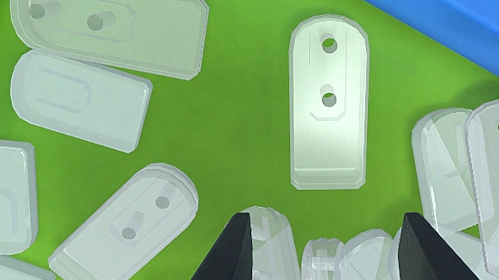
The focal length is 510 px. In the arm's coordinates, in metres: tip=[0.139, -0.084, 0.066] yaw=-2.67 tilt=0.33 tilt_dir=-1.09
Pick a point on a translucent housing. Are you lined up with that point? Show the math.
Translucent housing: at (317, 159)
Spot straight below the gripper: (320, 169)
Error right in the image: about -0.001 m
Error up in the image: about 0.003 m
Image right, in the arm's axes = (cos(yaw), sin(yaw)) = (cos(-2.67), sin(-2.67)) = (-0.891, -0.454)
Image up, in the arm's axes = (-sin(yaw), cos(yaw)) = (0.454, -0.891)
Move = error right * image right + error up * image up = -0.001 * (-0.891, -0.454) + 0.003 * (0.454, -0.891) = (0.002, -0.002) m
Target = tip + move = (0.139, -0.084) + (0.002, -0.002) = (0.141, -0.086) m
Length of the move = sqrt(0.002^2 + (-0.002)^2) = 0.003 m
Lined up (within 0.02 m)? 0.003 < 0.02, so yes
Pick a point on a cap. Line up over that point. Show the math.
Cap: at (49, 103)
Spot straight below the gripper: (320, 169)
Error right in the image: about -0.075 m
Error up in the image: about 0.019 m
Image right, in the arm's axes = (cos(yaw), sin(yaw)) = (cos(-2.67), sin(-2.67)) = (-0.891, -0.454)
Image up, in the arm's axes = (-sin(yaw), cos(yaw)) = (0.454, -0.891)
Move = error right * image right + error up * image up = -0.075 * (-0.891, -0.454) + 0.019 * (0.454, -0.891) = (0.075, 0.017) m
Target = tip + move = (0.139, -0.084) + (0.075, 0.017) = (0.214, -0.067) m
Length of the move = sqrt(0.075^2 + 0.017^2) = 0.077 m
Already lined up (within 0.02 m)? 0.077 >= 0.02, so no
